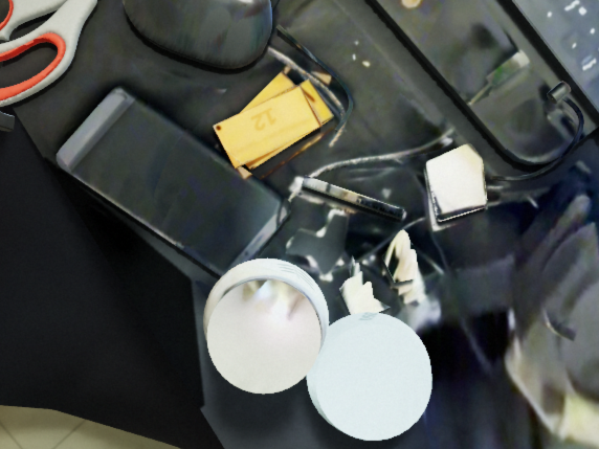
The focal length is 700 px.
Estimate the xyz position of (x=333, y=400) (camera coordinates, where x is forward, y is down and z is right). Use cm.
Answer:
(45.6, 11.4, 2.2)

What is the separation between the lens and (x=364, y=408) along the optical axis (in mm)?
457

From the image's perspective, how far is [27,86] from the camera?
0.499 meters

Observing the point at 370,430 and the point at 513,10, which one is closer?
the point at 370,430

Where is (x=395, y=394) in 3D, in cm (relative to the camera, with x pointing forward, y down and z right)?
(45.8, 11.0, 6.2)

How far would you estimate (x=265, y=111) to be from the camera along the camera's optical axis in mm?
506

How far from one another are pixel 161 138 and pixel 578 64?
29.8cm

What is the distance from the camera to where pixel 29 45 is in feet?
1.654

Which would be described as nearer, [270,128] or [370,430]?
[370,430]

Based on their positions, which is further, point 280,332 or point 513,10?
point 513,10

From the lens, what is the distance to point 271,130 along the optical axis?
50.5 cm

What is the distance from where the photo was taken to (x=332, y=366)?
1.499 ft

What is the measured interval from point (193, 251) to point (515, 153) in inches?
9.49

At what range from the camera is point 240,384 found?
0.406m

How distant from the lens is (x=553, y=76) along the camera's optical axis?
19.98 inches

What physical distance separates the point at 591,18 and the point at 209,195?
11.60 inches

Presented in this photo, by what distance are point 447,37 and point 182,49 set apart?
0.189m
